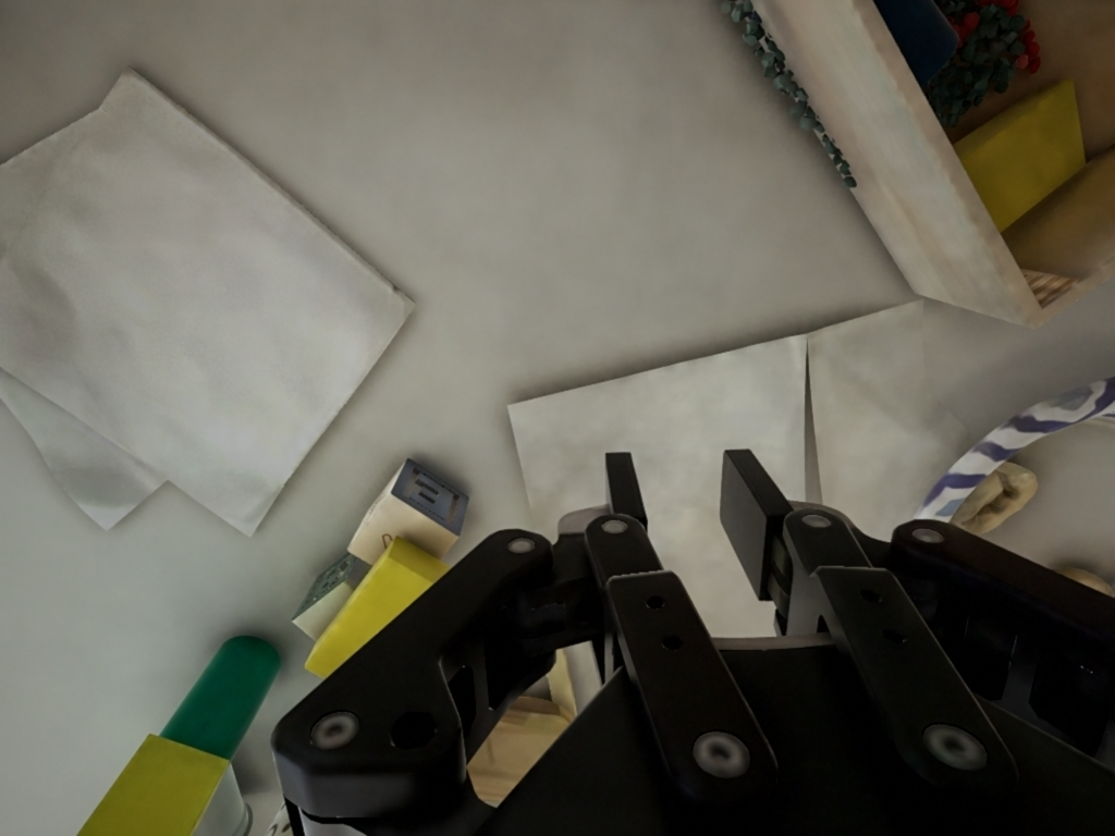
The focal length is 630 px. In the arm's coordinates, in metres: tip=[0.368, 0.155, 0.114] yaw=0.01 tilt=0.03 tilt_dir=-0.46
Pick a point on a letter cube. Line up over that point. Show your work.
Letter cube: at (416, 494)
Where the gripper would land: (636, 397)
Error right in the picture: about -0.084 m
Error up in the picture: about -0.030 m
Picture right, in the arm's axes = (cos(yaw), sin(yaw)) = (cos(0.01), sin(0.01)) = (1.000, 0.010)
Picture up, in the arm's axes = (-sin(yaw), cos(yaw)) = (-0.010, 1.000)
Move = error right * picture right + error up * picture up = -0.084 * (1.000, 0.010) + (-0.030) * (-0.010, 1.000) = (-0.084, -0.031) m
Goal = tip + move = (0.368, 0.155) + (-0.084, -0.031) = (0.284, 0.124) m
Length of the move = sqrt((-0.084)^2 + (-0.031)^2) = 0.090 m
Lined up already (within 0.02 m)? 0.090 >= 0.02, so no
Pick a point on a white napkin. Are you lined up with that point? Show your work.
White napkin: at (113, 304)
Where the gripper would land: (636, 397)
Error right in the picture: about -0.190 m
Error up in the picture: about 0.042 m
Picture right, in the arm's axes = (cos(yaw), sin(yaw)) = (cos(0.01), sin(0.01)) = (1.000, 0.010)
Picture up, in the arm's axes = (-sin(yaw), cos(yaw)) = (-0.010, 1.000)
Move = error right * picture right + error up * picture up = -0.190 * (1.000, 0.010) + 0.042 * (-0.010, 1.000) = (-0.190, 0.040) m
Goal = tip + move = (0.368, 0.155) + (-0.190, 0.040) = (0.178, 0.195) m
Length of the move = sqrt((-0.190)^2 + 0.040^2) = 0.194 m
Lined up (within 0.02 m)? 0.194 >= 0.02, so no
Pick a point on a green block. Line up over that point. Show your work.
Green block: at (235, 688)
Where the gripper would land: (636, 397)
Error right in the picture: about -0.166 m
Error up in the picture: about -0.110 m
Picture right, in the arm's axes = (cos(yaw), sin(yaw)) = (cos(0.01), sin(0.01)) = (1.000, 0.010)
Picture up, in the arm's axes = (-sin(yaw), cos(yaw)) = (-0.010, 1.000)
Move = error right * picture right + error up * picture up = -0.166 * (1.000, 0.010) + (-0.110) * (-0.010, 1.000) = (-0.165, -0.112) m
Goal = tip + move = (0.368, 0.155) + (-0.165, -0.112) = (0.203, 0.043) m
Length of the move = sqrt((-0.165)^2 + (-0.112)^2) = 0.199 m
Lined up already (within 0.02 m)? 0.199 >= 0.02, so no
